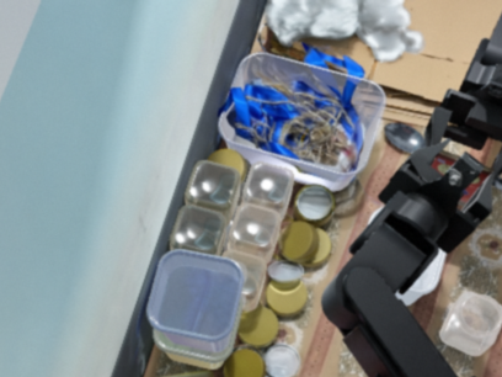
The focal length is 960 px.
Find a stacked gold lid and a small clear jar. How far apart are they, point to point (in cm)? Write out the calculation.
Stacked gold lid: at (300, 243), depth ≈ 134.1 cm
Small clear jar: at (474, 316), depth ≈ 131.4 cm
Difference across the image ≈ 25.2 cm
Depth difference = 134.1 - 131.4 = 2.7 cm
Total distance = sqrt(difference across the image^2 + depth difference^2) = sqrt(25.2^2 + 2.7^2) = 25.3 cm
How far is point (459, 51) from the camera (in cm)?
143.2
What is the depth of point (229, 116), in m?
1.350
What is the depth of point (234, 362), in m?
1.298
